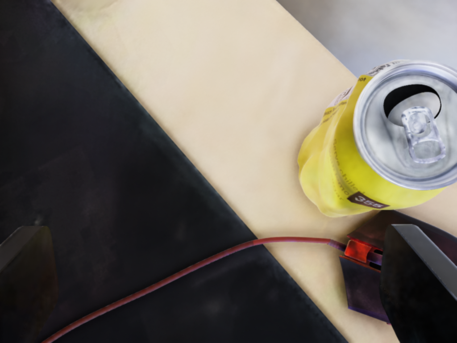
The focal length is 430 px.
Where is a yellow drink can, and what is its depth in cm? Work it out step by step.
Pixel: (370, 153)
Edge pixels: (377, 66), (377, 209)
Apparent size = 209 - 66 = 143 px
Real size ≈ 6.4 cm
Distance = focal length · real size / apparent size = 430 · 6.4 / 143 = 19.2 cm
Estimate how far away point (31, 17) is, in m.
0.297
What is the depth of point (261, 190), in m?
0.287
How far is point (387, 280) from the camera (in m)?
0.104
